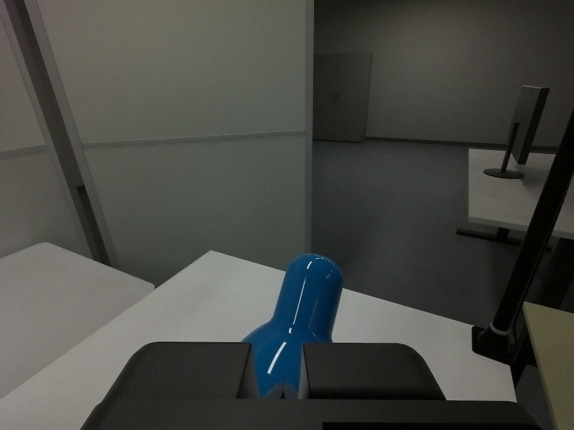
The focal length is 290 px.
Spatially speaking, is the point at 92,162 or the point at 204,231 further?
the point at 204,231

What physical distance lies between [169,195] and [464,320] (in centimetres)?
171.7

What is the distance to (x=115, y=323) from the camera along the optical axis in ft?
2.188

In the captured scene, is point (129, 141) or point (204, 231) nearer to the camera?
point (129, 141)

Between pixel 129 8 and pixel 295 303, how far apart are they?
120.5 cm

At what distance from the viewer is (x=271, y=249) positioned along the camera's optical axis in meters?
1.490

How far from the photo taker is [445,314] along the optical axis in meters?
1.694

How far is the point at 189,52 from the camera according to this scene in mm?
1071

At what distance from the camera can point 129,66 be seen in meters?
1.048

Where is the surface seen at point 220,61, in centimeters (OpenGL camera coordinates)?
(-25.5, 58.6, -110.5)

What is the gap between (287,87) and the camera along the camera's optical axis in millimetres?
1197

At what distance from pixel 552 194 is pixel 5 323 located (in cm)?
112.7

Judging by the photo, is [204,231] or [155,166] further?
[204,231]

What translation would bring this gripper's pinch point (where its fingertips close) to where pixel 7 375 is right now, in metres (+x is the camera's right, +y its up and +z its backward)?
(-0.534, -0.220, -0.410)

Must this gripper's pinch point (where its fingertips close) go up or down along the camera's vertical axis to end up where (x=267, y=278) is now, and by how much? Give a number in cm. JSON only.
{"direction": "down", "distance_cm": 9.0}

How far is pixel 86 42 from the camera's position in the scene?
993mm

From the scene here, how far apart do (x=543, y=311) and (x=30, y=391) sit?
45.37 inches

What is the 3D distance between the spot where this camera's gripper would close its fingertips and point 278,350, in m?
0.066

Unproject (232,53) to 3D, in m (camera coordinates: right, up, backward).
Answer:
(-0.208, 0.616, -1.103)

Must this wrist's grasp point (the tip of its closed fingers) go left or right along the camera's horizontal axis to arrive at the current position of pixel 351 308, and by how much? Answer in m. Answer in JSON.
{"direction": "right", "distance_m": 0.156}

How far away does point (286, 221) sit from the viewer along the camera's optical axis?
1.444 metres

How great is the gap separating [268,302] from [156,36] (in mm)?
999

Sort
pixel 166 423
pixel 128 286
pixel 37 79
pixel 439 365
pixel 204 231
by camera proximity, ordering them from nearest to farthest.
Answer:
pixel 166 423 < pixel 439 365 < pixel 128 286 < pixel 37 79 < pixel 204 231

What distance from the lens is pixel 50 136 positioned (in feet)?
3.515

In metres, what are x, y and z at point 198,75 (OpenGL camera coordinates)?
(-0.339, 0.534, -1.107)

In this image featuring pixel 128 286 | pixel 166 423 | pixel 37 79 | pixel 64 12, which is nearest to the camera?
pixel 166 423

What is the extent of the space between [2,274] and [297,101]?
1167 mm
